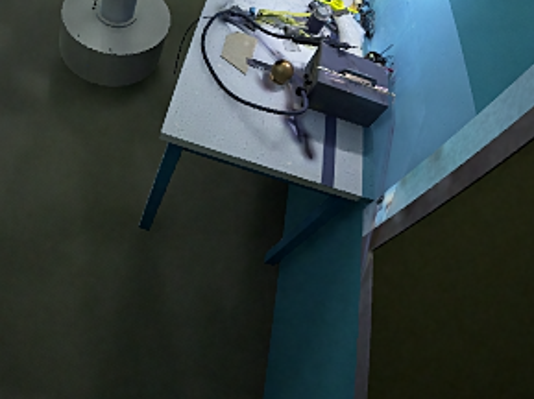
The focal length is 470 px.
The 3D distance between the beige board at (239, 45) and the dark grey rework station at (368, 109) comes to 0.46 metres.
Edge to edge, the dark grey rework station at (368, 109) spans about 0.29 metres.
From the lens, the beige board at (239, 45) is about 1.47 metres away.
